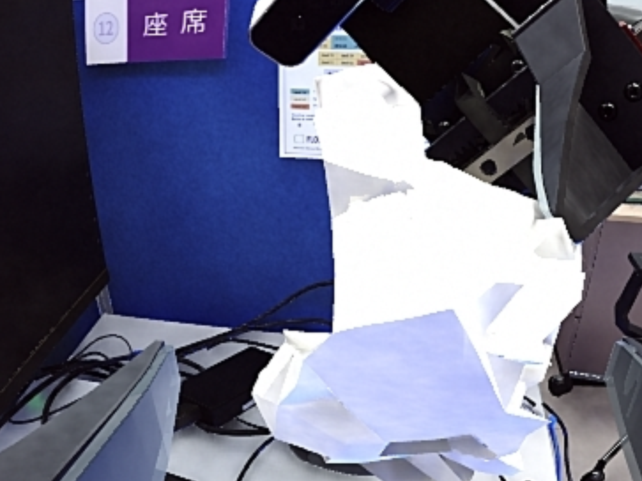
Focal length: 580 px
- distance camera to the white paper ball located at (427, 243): 7.7cm.
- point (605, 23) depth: 14.2cm.
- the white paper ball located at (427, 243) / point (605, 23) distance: 11.1cm.
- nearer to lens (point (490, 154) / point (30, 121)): Point (490, 154).
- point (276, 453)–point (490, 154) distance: 40.5cm.
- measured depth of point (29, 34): 35.3cm.
